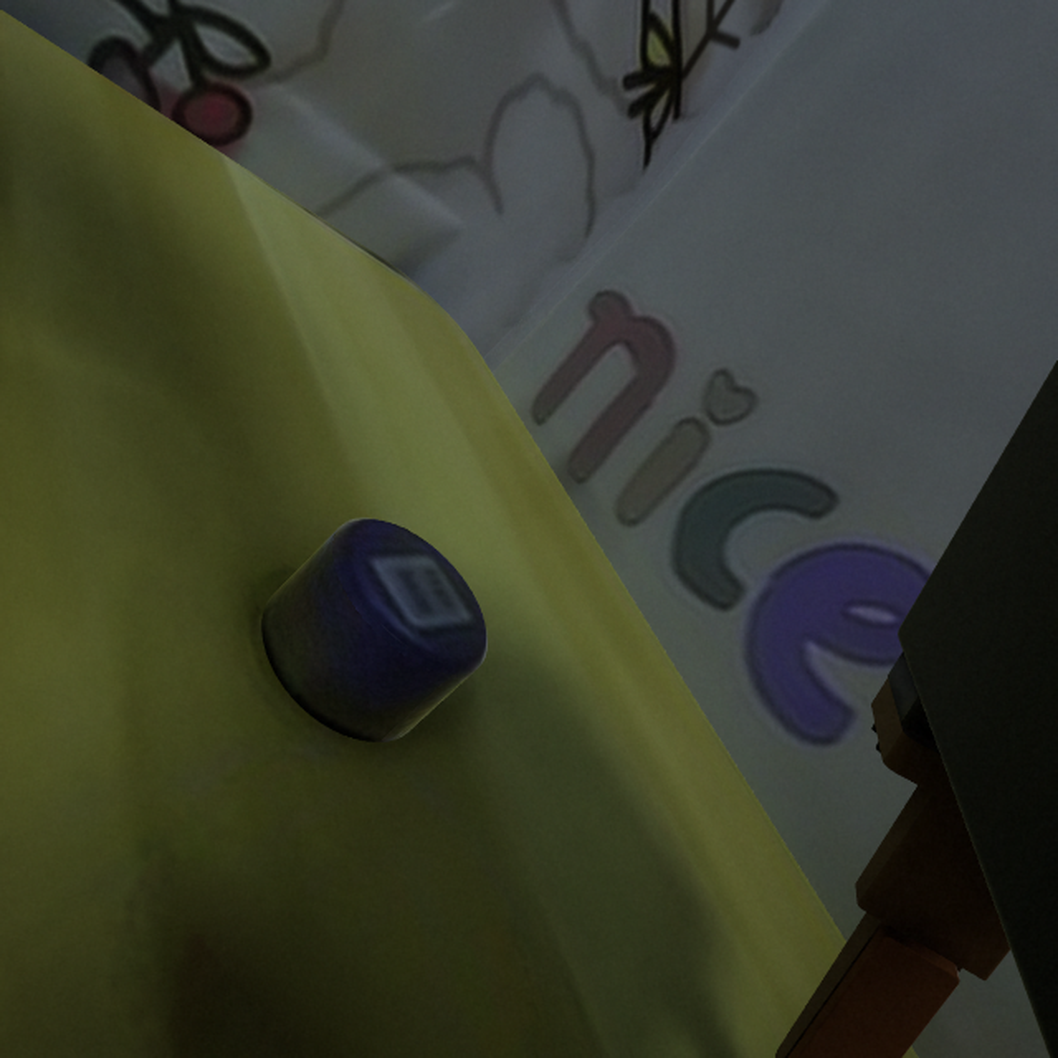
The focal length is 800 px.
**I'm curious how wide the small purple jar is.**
Approx. 1.5 inches.

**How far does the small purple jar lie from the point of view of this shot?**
Approx. 5.0 inches.

